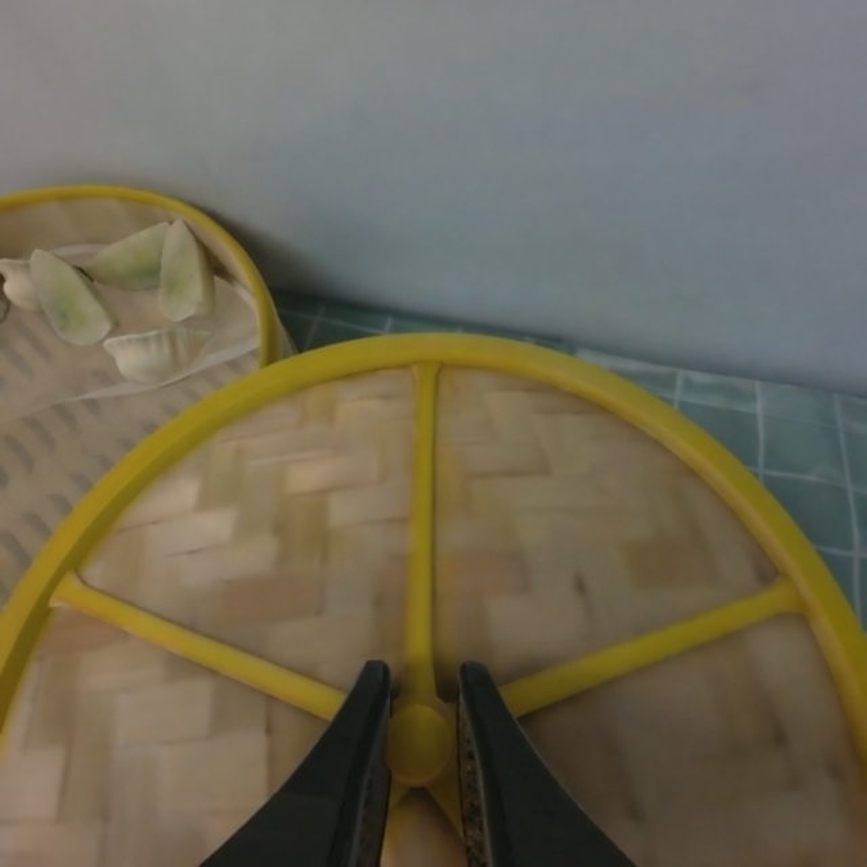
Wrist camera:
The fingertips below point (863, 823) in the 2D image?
No.
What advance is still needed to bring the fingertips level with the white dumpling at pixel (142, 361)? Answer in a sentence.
Along the gripper's pointing direction, the white dumpling at pixel (142, 361) lies ahead of the fingertips by 18.0 centimetres.
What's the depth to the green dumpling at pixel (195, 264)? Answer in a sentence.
The range from the camera to the green dumpling at pixel (195, 264) is 30.6 centimetres.
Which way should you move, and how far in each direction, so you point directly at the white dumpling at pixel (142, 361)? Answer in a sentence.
To aim the arm at the white dumpling at pixel (142, 361), jog it 15.2 centimetres left and 5.4 centimetres up.
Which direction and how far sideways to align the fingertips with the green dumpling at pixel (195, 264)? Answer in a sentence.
Laterally, the green dumpling at pixel (195, 264) lies away from the gripper tips by 13.5 centimetres left.
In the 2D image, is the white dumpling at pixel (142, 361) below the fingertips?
No.
